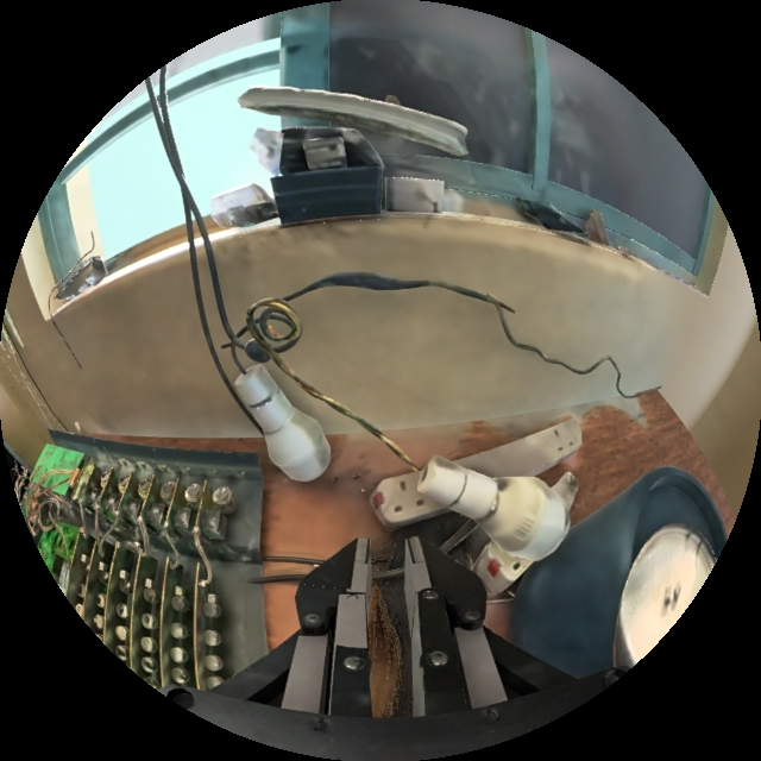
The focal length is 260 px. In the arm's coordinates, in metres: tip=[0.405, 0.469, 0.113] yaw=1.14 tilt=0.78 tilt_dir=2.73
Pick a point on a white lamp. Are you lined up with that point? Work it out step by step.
White lamp: at (491, 502)
Going straight down, the gripper lands at: (386, 584)
Error right in the picture ≈ 0.078 m
Error up in the picture ≈ 0.049 m
Picture right, in the arm's axes = (cos(yaw), sin(yaw)) = (cos(1.14), sin(1.14)) = (0.418, 0.909)
Picture up, in the arm's axes = (-sin(yaw), cos(yaw)) = (-0.909, 0.418)
Move = error right × picture right + error up × picture up = 0.078 × (0.418, 0.909) + 0.049 × (-0.909, 0.418) = (-0.012, 0.091) m
Goal = tip + move = (0.405, 0.469) + (-0.012, 0.091) = (0.393, 0.560) m
Length of the move = √((-0.012)² + 0.091²) = 0.092 m
Lined up (within 0.02 m)? 0.092 ≥ 0.02, so no
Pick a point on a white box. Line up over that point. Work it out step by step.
White box: at (398, 199)
Going straight down, the gripper lands at: (386, 584)
Error right in the picture ≈ 0.012 m
Error up in the picture ≈ 0.200 m
Picture right, in the arm's axes = (cos(yaw), sin(yaw)) = (cos(1.14), sin(1.14)) = (0.418, 0.909)
Picture up, in the arm's axes = (-sin(yaw), cos(yaw)) = (-0.909, 0.418)
Move = error right × picture right + error up × picture up = 0.012 × (0.418, 0.909) + 0.200 × (-0.909, 0.418) = (-0.177, 0.095) m
Goal = tip + move = (0.405, 0.469) + (-0.177, 0.095) = (0.228, 0.564) m
Length of the move = √((-0.177)² + 0.095²) = 0.201 m
Already lined up (within 0.02 m)? 0.201 ≥ 0.02, so no
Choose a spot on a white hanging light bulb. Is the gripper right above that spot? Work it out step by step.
White hanging light bulb: at (285, 431)
Going straight down, the gripper lands at: (386, 584)
Error right in the picture ≈ -0.091 m
Error up in the picture ≈ 0.120 m
Picture right, in the arm's axes = (cos(yaw), sin(yaw)) = (cos(1.14), sin(1.14)) = (0.418, 0.909)
Picture up, in the arm's axes = (-sin(yaw), cos(yaw)) = (-0.909, 0.418)
Move = error right × picture right + error up × picture up = -0.091 × (0.418, 0.909) + 0.120 × (-0.909, 0.418) = (-0.147, -0.033) m
Goal = tip + move = (0.405, 0.469) + (-0.147, -0.033) = (0.258, 0.436) m
Length of the move = √((-0.147)² + (-0.033)²) = 0.151 m
Lined up (within 0.02 m)? 0.151 ≥ 0.02, so no
